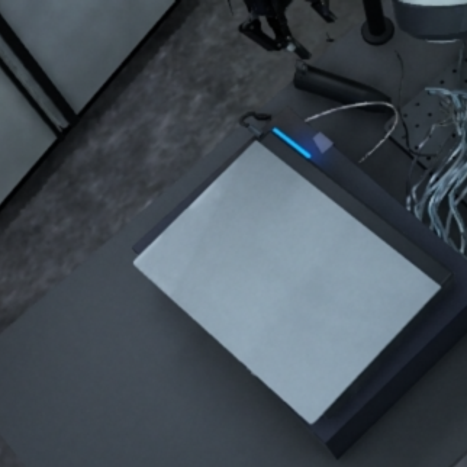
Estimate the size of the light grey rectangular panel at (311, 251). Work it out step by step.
Real size ≈ 26.6 cm
Edge pixels: (227, 350), (359, 197)
Apparent size = sqrt((359 - 227)^2 + (350 - 197)^2) = 202 px
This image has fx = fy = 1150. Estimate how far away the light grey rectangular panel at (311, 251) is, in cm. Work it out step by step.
Depth = focal length * real size / apparent size = 1150 * 26.6 / 202 = 151.4 cm
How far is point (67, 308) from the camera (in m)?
1.682
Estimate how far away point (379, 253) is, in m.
1.478
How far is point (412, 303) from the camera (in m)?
1.444
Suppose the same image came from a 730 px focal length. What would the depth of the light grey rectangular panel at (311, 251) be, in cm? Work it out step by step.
Depth = focal length * real size / apparent size = 730 * 26.6 / 202 = 96.1 cm
